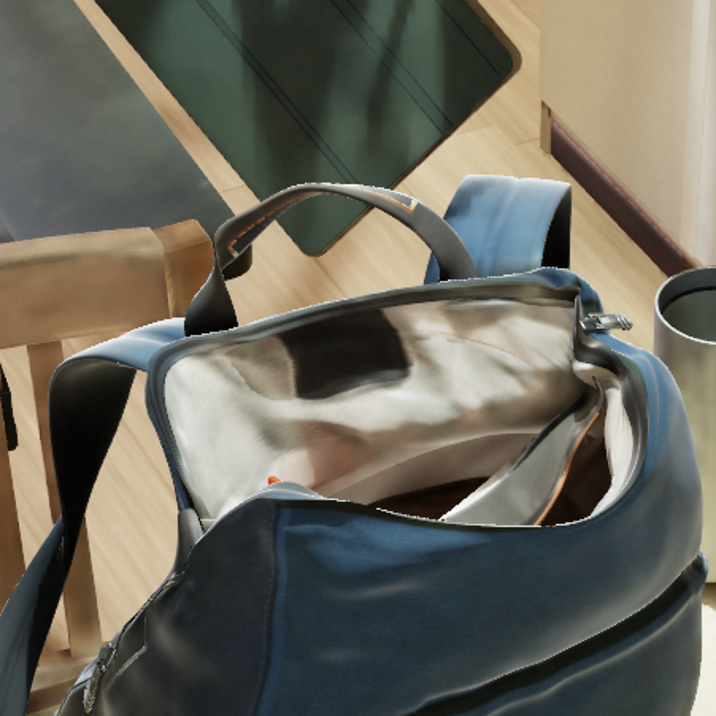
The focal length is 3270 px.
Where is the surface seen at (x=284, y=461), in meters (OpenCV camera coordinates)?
(-0.039, 0.055, 1.743)

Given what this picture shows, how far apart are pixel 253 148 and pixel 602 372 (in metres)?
0.368

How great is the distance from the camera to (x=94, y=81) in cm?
248.1

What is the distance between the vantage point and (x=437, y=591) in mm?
1611

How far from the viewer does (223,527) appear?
163.5 cm

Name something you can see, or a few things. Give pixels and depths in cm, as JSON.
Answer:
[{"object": "navy blue backpack", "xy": [504, 564], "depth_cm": 160.5}]

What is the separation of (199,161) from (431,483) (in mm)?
1951

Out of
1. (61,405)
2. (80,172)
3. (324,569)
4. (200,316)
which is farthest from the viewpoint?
(80,172)

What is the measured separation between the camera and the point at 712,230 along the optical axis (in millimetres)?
3449

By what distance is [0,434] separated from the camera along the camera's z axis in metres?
2.211

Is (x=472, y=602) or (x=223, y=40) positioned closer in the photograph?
(x=472, y=602)

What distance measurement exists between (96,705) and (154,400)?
0.218 metres

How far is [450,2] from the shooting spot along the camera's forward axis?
1.901 metres

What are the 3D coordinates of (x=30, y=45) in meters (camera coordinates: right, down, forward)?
(-0.252, -0.241, 2.523)

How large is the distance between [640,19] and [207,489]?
6.085ft

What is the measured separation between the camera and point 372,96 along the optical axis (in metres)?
1.941

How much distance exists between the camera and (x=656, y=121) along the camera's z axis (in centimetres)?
349.7

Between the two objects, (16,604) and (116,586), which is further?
(116,586)
